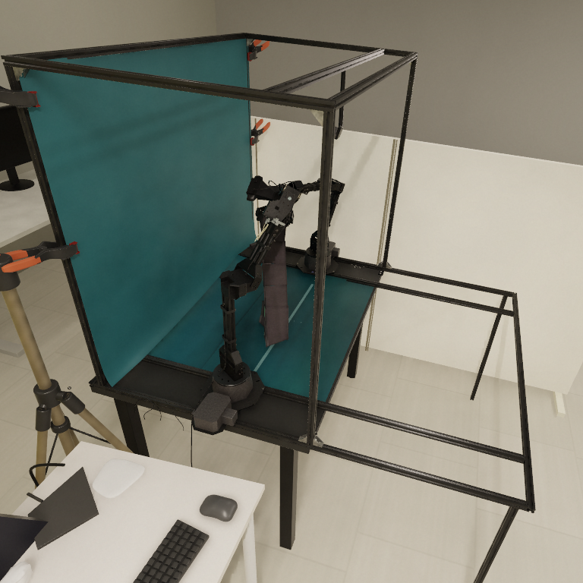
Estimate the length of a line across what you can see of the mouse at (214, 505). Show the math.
Actual span ≈ 9.6 cm
Edge pixels: (202, 502), (235, 512)
Span in pixels = sqrt((235 - 202)^2 + (512 - 502)^2) = 34 px
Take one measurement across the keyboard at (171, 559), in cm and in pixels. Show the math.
Actual span ≈ 9.5 cm
Edge pixels: (156, 548), (186, 570)
Span in pixels = sqrt((186 - 156)^2 + (570 - 548)^2) = 37 px
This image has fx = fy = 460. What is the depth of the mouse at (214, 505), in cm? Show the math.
Distance = focal length * actual span / span in pixels = 460 * 9.6 / 34 = 129.9 cm
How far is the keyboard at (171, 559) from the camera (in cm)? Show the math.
Distance = focal length * actual span / span in pixels = 460 * 9.5 / 37 = 118.1 cm
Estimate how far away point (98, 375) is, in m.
1.524
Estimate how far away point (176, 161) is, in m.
1.683
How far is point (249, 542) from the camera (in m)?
1.410
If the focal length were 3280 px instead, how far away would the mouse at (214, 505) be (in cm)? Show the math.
Distance = focal length * actual span / span in pixels = 3280 * 9.6 / 34 = 926.1 cm
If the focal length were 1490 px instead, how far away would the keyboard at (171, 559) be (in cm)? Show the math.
Distance = focal length * actual span / span in pixels = 1490 * 9.5 / 37 = 382.6 cm
